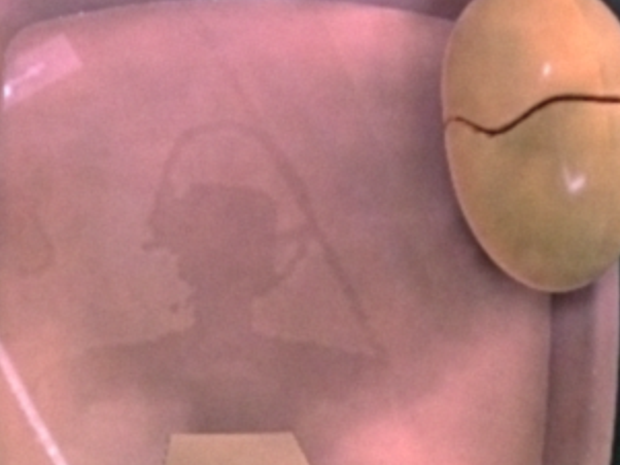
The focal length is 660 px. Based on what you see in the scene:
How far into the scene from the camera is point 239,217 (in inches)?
5.48

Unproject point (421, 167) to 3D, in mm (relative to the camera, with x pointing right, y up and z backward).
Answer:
(25, 14, -146)

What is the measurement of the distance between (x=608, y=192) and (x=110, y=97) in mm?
102

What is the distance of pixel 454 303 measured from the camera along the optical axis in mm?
146

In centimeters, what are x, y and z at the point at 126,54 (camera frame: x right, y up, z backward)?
(-3.9, 3.9, -13.7)

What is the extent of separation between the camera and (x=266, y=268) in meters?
0.140

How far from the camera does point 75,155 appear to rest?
5.29 inches

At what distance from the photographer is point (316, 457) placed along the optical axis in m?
0.139

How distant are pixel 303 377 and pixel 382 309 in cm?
2.2

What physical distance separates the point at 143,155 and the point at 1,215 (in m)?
0.034

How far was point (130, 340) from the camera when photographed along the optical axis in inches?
5.28

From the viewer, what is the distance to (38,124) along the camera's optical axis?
0.134 meters

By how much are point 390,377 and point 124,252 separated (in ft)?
0.209

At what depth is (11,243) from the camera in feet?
0.430
